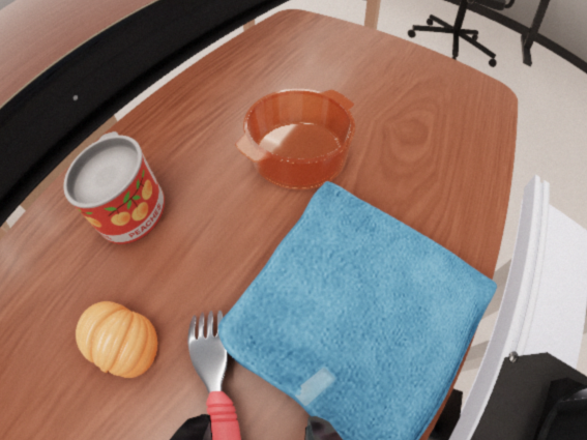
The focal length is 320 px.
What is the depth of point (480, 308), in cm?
17.6
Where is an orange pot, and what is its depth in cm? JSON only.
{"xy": [316, 154], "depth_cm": 26.7}
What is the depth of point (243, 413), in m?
0.166
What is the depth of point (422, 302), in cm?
18.3
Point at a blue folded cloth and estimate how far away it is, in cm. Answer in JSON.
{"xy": [348, 322], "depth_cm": 18.2}
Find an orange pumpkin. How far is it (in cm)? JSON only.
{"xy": [100, 336], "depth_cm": 16.5}
